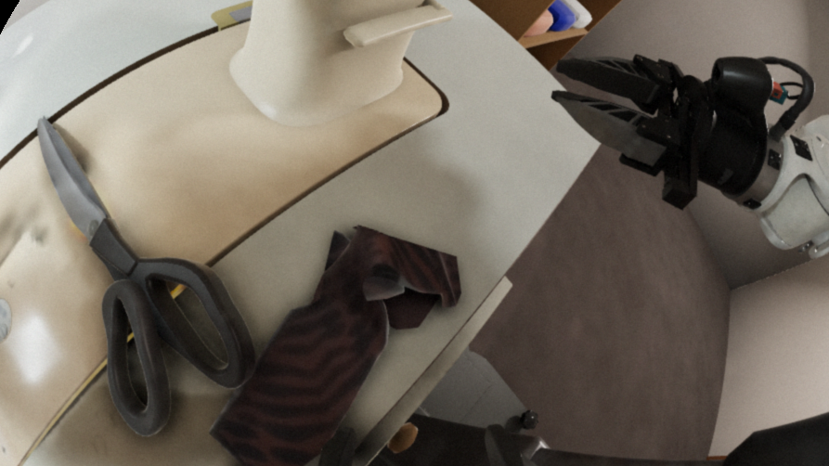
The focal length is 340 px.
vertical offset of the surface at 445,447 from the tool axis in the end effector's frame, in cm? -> 34.6 down
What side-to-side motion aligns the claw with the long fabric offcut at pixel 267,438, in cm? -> 7.5 left
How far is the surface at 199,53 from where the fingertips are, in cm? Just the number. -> 29.2
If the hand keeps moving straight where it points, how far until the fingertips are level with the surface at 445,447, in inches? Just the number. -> 8.1
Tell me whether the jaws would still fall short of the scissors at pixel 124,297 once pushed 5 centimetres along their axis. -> no
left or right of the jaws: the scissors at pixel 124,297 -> left
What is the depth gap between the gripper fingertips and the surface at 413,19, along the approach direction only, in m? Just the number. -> 0.140
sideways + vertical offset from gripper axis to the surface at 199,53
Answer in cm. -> 17.3 left, 16.5 up
